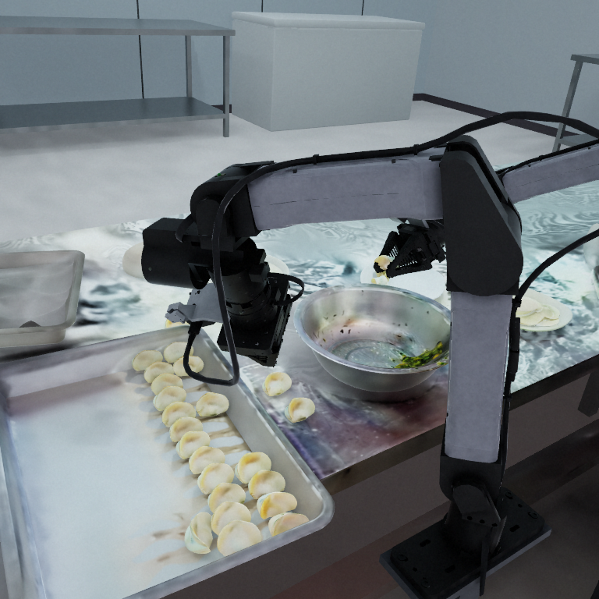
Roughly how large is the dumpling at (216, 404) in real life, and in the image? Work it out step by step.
Real size ~ 5.0 cm
Endpoints: (196, 404), (229, 404)
Size in the image = 229 - 196 = 33 px
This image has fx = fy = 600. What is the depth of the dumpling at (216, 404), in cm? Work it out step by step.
Depth = focal length * real size / size in the image = 600 * 5.0 / 33 = 90.9 cm
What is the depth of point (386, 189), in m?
0.53
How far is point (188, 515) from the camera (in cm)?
74.2
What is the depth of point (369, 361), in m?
1.06
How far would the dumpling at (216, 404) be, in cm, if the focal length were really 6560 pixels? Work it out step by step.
Depth = focal length * real size / size in the image = 6560 * 5.0 / 33 = 993.9 cm
